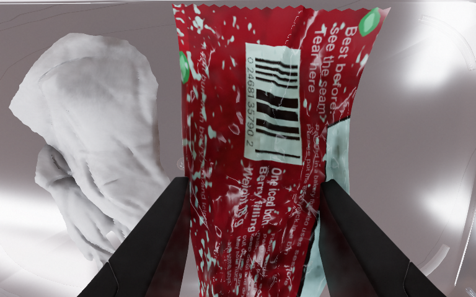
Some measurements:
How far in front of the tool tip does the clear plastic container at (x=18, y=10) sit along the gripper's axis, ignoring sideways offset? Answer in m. approx. 0.087 metres
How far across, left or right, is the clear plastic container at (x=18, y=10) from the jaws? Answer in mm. 101 millimetres to the left
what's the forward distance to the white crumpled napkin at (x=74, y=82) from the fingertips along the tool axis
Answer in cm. approx. 3.4 centimetres
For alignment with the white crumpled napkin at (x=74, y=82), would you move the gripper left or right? left
